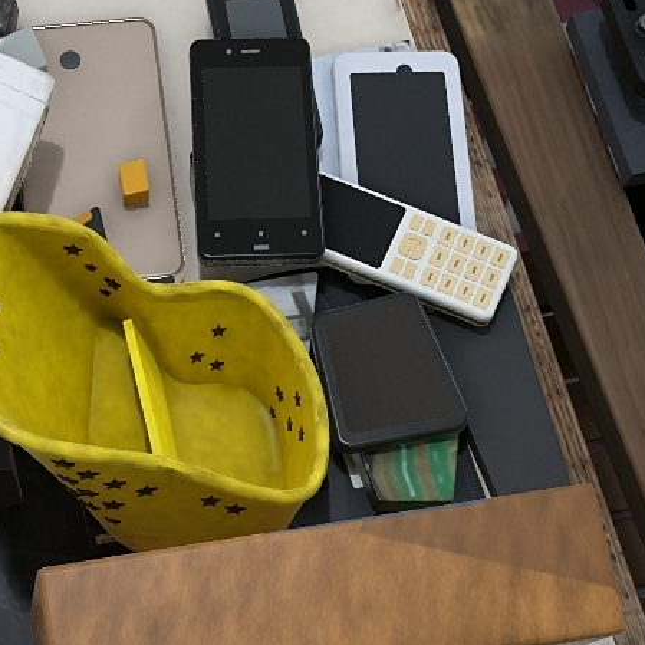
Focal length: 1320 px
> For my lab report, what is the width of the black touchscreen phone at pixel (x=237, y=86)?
around 2.4in
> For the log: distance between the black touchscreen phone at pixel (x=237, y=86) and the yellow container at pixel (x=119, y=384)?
around 6.8in
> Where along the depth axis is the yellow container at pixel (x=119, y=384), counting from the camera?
around 24.0in
